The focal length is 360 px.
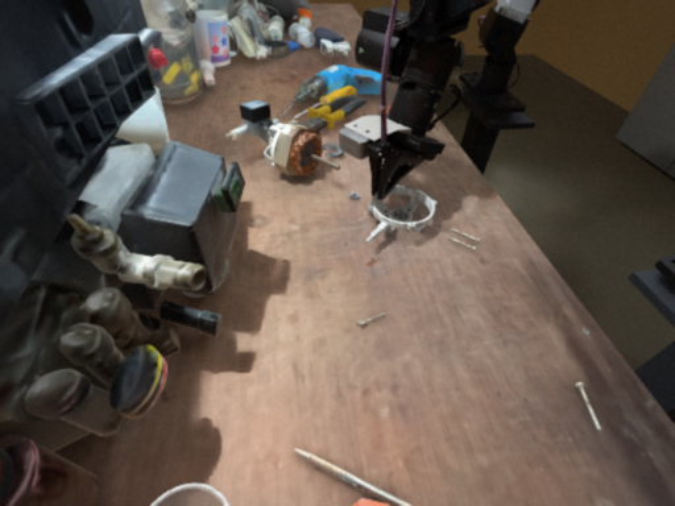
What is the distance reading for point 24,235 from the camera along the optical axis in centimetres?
21.2

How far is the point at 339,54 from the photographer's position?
3.405 ft

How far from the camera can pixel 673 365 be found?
43.4 centimetres

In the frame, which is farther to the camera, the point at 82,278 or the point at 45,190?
the point at 82,278

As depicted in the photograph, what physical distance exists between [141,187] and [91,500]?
0.245m

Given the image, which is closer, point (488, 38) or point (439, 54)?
point (439, 54)

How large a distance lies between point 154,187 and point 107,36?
0.134 metres

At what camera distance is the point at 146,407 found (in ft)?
0.805

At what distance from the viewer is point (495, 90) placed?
0.763 m

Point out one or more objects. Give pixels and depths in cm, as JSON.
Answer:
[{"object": "white spoked wheel", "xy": [404, 216], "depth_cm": 51.1}, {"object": "motor assembly", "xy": [298, 158], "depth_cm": 54.4}, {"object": "blue cordless drill", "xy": [356, 78], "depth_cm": 82.8}, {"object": "small black box", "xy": [257, 115], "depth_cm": 55.4}]

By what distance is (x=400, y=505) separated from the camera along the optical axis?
270 mm

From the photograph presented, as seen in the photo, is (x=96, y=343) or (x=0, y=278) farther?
(x=96, y=343)

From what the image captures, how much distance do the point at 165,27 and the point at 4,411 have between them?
69.6 cm

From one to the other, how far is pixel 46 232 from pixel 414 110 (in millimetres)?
390

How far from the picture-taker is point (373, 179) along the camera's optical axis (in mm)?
505

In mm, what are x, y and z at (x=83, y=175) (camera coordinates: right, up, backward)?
(-188, 57, -264)

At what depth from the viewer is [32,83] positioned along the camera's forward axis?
0.223m

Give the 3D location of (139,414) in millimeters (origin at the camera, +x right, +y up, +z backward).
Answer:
(-135, -110, -243)
